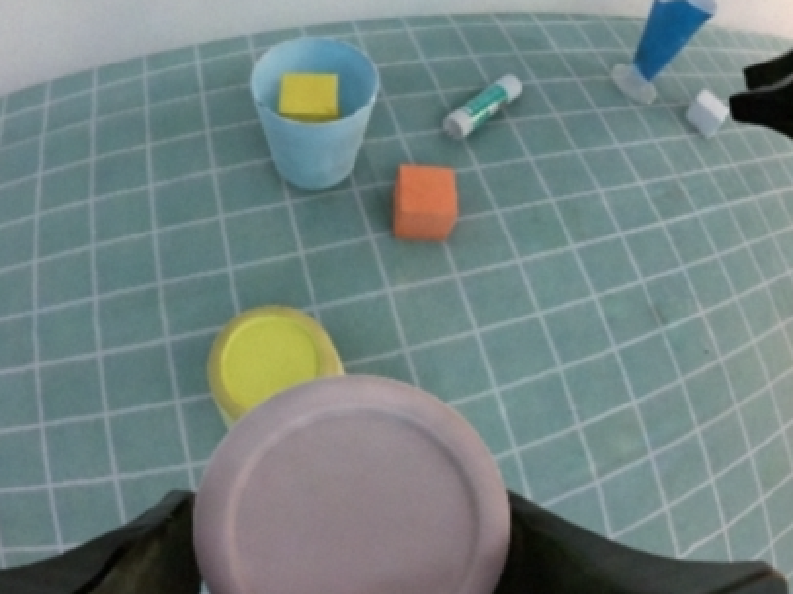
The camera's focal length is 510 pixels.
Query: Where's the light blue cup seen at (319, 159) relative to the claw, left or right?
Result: In the photo, the light blue cup seen at (319, 159) is found to the left of the gripper.
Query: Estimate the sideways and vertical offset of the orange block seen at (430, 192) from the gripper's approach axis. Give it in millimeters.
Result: Aligning the claw with the orange block seen at (430, 192) in the gripper's own frame takes 57 millimeters to the right and 93 millimeters up.
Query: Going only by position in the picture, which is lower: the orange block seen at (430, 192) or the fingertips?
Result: The fingertips are lower in the picture.
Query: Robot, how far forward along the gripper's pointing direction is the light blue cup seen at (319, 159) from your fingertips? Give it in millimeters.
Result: The along-axis distance from the fingertips to the light blue cup seen at (319, 159) works out to 203 millimeters.
